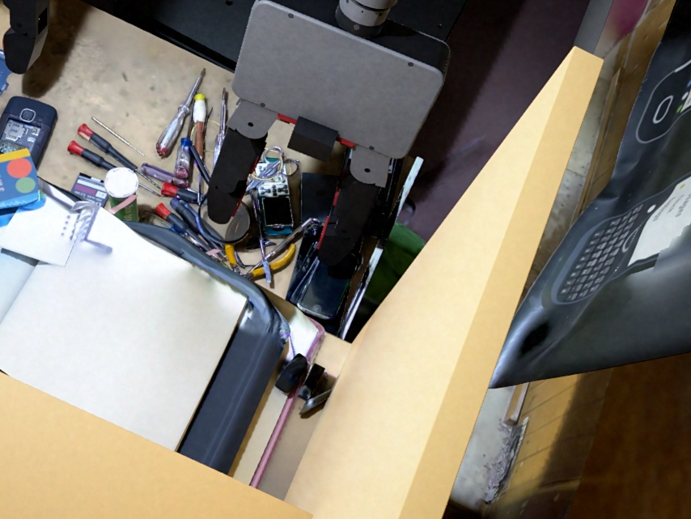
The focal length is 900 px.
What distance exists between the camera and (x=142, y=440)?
577 millimetres

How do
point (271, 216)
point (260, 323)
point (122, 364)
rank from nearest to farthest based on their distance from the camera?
1. point (122, 364)
2. point (260, 323)
3. point (271, 216)

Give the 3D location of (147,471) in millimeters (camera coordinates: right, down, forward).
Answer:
(-126, 135, 571)

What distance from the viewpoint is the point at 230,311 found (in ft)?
2.76

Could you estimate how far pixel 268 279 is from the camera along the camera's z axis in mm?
1037

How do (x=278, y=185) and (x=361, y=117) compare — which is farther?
(x=278, y=185)

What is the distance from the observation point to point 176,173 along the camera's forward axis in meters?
1.05

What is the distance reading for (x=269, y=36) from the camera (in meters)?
0.78

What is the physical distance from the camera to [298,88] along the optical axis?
81.4 cm

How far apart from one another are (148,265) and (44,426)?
0.921ft

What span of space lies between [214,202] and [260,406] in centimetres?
23.4

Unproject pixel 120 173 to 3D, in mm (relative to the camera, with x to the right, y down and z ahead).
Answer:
(-240, -92, 956)

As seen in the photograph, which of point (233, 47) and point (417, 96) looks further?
point (233, 47)

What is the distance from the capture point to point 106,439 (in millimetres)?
573

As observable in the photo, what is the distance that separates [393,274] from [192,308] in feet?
3.23

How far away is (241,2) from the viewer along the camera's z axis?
1515 millimetres

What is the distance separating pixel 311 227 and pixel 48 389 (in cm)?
40.1
